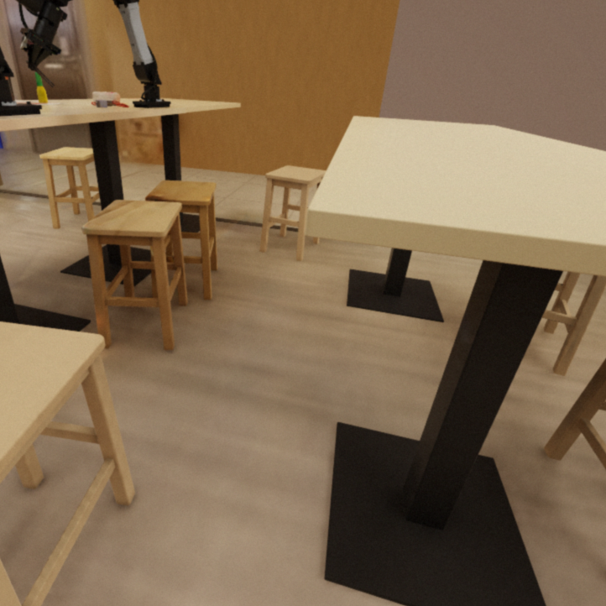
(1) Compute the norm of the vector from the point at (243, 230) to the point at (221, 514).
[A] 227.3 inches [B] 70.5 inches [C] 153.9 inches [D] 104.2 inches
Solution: [B]
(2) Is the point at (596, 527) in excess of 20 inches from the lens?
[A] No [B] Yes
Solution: [B]
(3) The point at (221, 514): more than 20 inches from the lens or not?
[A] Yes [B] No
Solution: [A]
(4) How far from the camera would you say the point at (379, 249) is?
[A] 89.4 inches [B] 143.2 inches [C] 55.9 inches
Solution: [A]
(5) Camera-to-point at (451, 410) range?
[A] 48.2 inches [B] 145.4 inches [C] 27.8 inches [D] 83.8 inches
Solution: [C]
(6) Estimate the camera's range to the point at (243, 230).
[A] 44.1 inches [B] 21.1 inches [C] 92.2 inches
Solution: [C]
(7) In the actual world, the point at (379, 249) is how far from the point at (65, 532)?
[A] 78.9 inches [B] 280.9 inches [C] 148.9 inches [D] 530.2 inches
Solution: [A]
